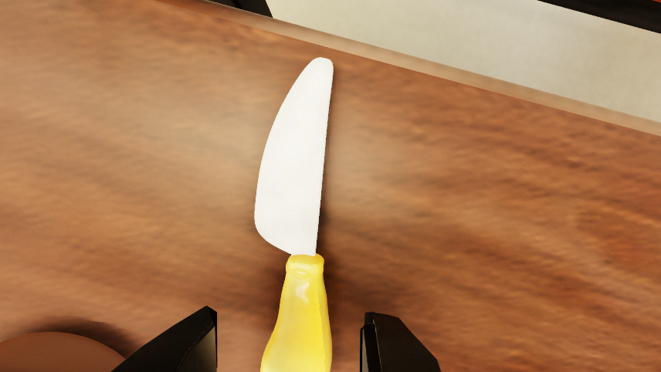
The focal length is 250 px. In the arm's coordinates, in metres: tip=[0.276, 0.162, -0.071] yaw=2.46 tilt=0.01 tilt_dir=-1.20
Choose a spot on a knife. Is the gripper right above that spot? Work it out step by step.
Knife: pixel (290, 182)
Spot straight below the gripper: (295, 316)
Error right in the picture ≈ -0.002 m
Error up in the picture ≈ 0.046 m
Picture right, in the arm's axes = (cos(yaw), sin(yaw)) = (cos(2.46), sin(2.46)) = (-0.777, 0.630)
Picture up, in the arm's axes = (-sin(yaw), cos(yaw)) = (-0.630, -0.777)
Move = error right × picture right + error up × picture up = -0.002 × (-0.777, 0.630) + 0.046 × (-0.630, -0.777) = (-0.027, -0.037) m
New position = tip + move = (0.276, 0.162) + (-0.027, -0.037) = (0.249, 0.125) m
Distance to move = √((-0.027)² + (-0.037)²) = 0.046 m
Lined up (within 0.02 m)? 0.046 ≥ 0.02, so no
